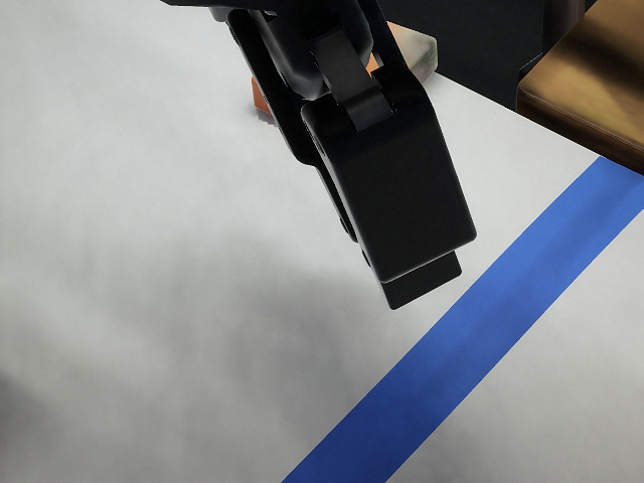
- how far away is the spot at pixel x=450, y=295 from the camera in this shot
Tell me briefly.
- That's 774 millimetres.
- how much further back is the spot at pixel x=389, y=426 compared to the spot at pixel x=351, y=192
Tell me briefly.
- 133 millimetres farther.
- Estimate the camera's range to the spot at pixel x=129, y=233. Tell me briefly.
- About 795 millimetres.
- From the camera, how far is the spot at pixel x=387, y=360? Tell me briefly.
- The spot at pixel x=387, y=360 sits about 758 millimetres away.
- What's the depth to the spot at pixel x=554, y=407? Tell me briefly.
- Somewhere near 744 millimetres.
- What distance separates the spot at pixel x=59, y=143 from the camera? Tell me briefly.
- Somewhere near 822 millimetres.
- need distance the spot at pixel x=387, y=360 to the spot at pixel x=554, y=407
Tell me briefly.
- Approximately 51 millimetres.
